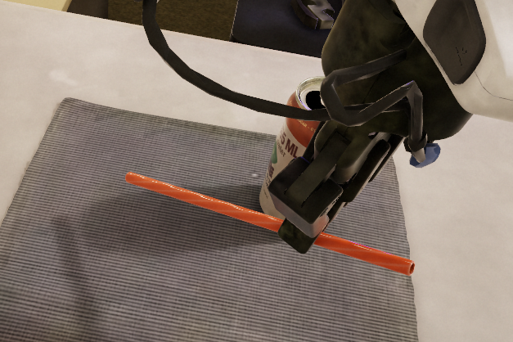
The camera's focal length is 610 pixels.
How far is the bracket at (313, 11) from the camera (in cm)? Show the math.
Real size ≈ 5.2 cm
Opposite edges: (294, 11), (334, 11)
Apparent size = 334 - 294 = 40 px
Depth = focal length · real size / apparent size = 610 · 5.2 / 40 = 79.3 cm
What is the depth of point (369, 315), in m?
0.462
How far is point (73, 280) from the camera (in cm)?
45.3
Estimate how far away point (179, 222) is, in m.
0.506
